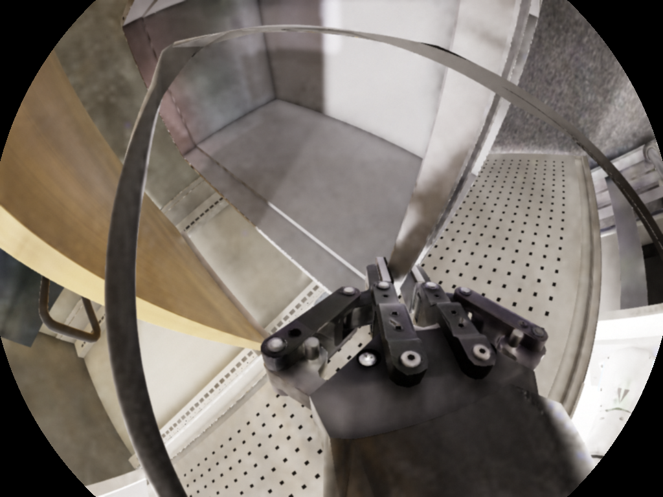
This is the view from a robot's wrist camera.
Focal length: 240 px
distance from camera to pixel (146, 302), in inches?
From the viewpoint of this photo, pixel (146, 302) is 6.4 inches away.
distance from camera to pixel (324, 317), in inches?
From the viewpoint of this photo, pixel (324, 317) is 3.8 inches away.
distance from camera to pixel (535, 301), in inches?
From the viewpoint of this photo, pixel (535, 301) is 13.4 inches away.
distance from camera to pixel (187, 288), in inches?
From the viewpoint of this photo, pixel (187, 288) is 12.9 inches away.
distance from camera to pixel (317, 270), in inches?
From the viewpoint of this photo, pixel (317, 270) is 12.5 inches away.
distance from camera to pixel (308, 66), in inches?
From the viewpoint of this photo, pixel (308, 66) is 16.7 inches away.
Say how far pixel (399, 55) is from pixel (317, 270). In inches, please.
The segment joining pixel (399, 55) and pixel (317, 270) has a length of 14.6 inches.
